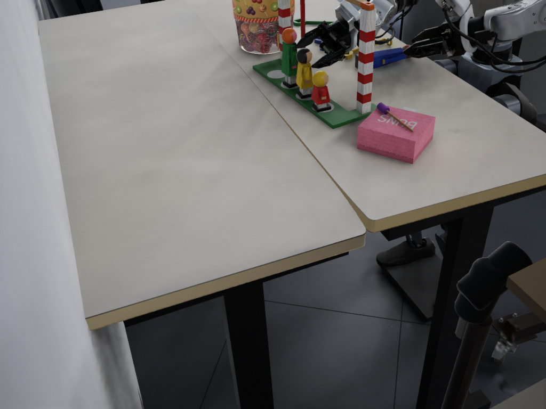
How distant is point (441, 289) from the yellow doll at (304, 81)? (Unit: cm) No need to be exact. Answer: 48cm
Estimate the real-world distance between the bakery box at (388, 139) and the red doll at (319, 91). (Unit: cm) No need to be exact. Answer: 19cm
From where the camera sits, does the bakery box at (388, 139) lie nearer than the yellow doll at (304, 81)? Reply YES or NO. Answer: YES
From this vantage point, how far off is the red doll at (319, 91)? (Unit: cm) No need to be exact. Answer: 106cm
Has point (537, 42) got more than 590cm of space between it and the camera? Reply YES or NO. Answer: NO
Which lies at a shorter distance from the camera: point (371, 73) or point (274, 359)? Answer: Point (371, 73)
